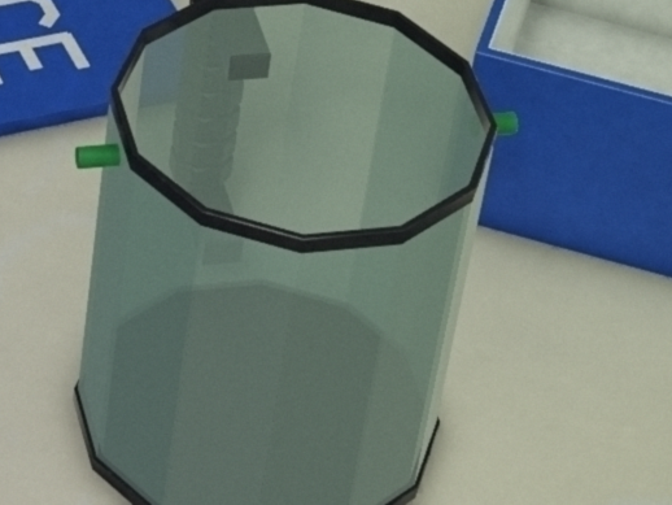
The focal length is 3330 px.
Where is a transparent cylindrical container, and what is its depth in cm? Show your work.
Position in the image: (300, 310)
Opposite edges: (97, 213), (458, 307)
Span in the image = √((458 - 97)² + (307 - 213)²) = 373 px
Real span ≈ 10.2 cm
Distance from the camera = focal length · real span / span in the image = 3330 · 10.2 / 373 = 91.1 cm
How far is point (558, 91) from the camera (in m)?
1.013
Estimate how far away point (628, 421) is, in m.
0.995
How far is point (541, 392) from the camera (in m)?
1.000
